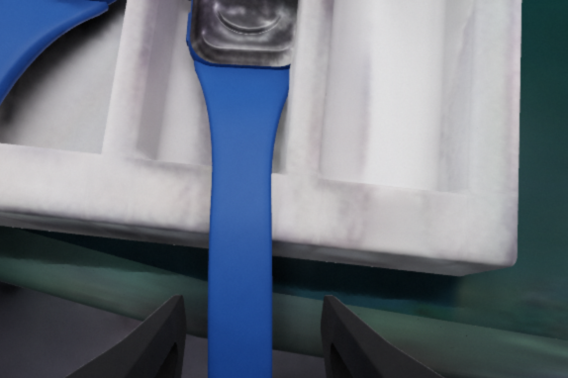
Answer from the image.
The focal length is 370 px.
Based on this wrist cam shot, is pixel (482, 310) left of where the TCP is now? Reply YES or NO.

NO

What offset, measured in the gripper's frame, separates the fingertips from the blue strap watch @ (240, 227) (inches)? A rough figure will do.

0 left, 1 up, 0 forward

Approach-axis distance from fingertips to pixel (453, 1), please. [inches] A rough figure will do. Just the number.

3

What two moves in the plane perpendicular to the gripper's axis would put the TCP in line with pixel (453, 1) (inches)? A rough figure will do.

3 right, 3 up

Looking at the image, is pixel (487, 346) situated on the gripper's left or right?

right

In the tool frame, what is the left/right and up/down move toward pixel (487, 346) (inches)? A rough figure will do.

3 right, 1 down

